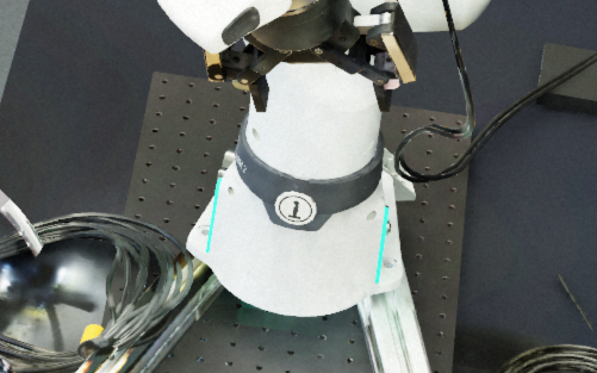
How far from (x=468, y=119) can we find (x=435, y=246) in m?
0.302

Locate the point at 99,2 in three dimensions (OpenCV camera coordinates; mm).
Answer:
(-193, -178, 3382)

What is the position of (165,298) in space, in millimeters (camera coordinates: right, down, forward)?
(-114, 95, 2964)

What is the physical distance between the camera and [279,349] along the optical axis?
299.9cm

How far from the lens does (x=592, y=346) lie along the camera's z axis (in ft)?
10.063

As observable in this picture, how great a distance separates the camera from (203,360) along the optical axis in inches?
117.29

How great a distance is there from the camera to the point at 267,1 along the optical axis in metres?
2.356

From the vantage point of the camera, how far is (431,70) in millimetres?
3355

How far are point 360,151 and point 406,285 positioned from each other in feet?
0.605

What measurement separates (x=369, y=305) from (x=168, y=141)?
0.312 metres

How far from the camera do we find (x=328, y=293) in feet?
9.699

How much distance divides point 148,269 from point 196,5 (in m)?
0.729

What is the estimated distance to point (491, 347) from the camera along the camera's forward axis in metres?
3.051

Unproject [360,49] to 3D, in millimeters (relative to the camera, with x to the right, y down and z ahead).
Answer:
(44, -98, 2477)

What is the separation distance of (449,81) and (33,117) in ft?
1.341

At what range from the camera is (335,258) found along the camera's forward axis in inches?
115.81

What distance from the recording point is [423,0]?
2758 millimetres

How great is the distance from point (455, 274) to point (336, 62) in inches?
26.24
